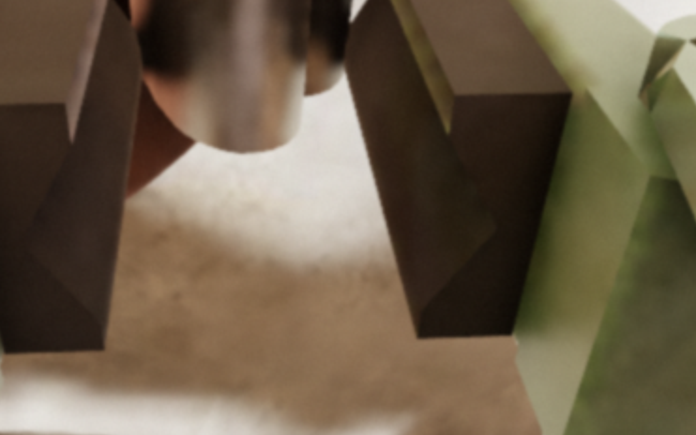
camera range to the metal cookie cutter at (x=276, y=30): 83 mm
camera range to pixel (x=558, y=329): 58 mm
camera range to pixel (x=143, y=149): 124 mm
camera range to pixel (x=595, y=8): 64 mm
camera range to pixel (x=154, y=90): 97 mm
camera range to pixel (x=336, y=59): 101 mm
pixel (x=438, y=255) observed depth: 66 mm
